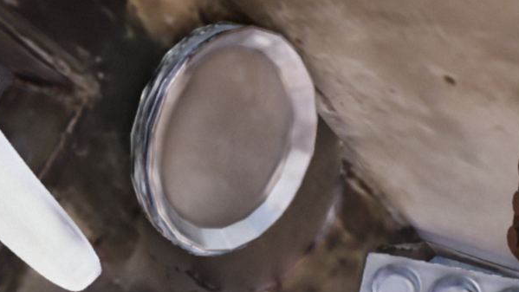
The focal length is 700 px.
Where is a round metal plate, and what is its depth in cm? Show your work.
Pixel: (230, 120)
Endpoints: (196, 248), (270, 30)
Span in pixels = √((270 - 196)² + (248 - 30)²) = 230 px
Actual span ≈ 20.5 cm
Depth = focal length · actual span / span in pixels = 700 · 20.5 / 230 = 62.4 cm
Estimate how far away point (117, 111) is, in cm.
57.8
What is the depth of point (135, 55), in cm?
57.5
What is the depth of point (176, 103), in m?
0.593
